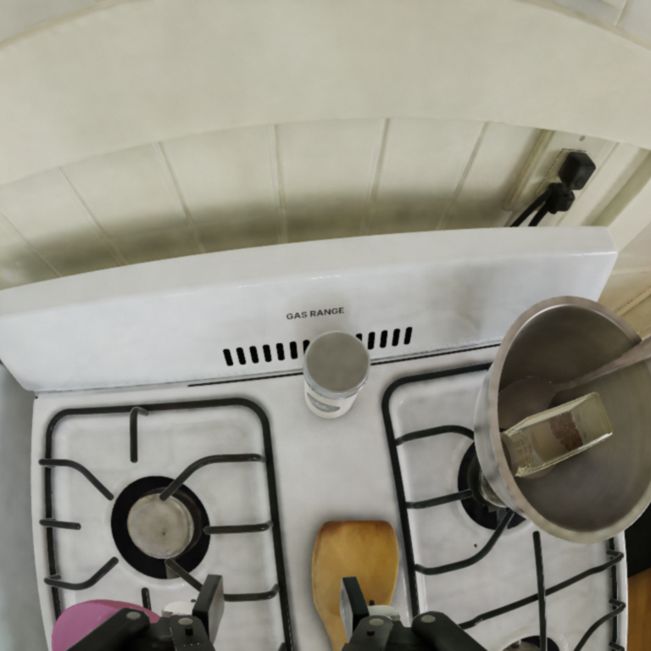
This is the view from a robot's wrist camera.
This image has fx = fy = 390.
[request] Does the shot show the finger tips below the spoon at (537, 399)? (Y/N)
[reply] Y.
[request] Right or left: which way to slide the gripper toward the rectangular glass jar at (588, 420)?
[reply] That's right.
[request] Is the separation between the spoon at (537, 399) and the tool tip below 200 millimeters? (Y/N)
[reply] N
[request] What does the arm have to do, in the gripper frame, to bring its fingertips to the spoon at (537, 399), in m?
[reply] Using the gripper's own axes, the move from the fingertips to the spoon at (537, 399) is 0.211 meters to the right, 0.081 meters up and 0.106 meters forward.
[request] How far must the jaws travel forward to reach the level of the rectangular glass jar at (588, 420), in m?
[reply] About 0.072 meters along the axis.
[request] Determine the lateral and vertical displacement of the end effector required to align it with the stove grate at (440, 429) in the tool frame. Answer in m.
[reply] It's 0.127 meters to the right and 0.061 meters up in the gripper's frame.
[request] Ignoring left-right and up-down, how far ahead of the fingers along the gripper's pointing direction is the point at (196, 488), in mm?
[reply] 172 millimeters along the approach axis.
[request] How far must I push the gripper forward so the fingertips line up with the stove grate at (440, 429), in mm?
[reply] Roughly 129 millimeters.
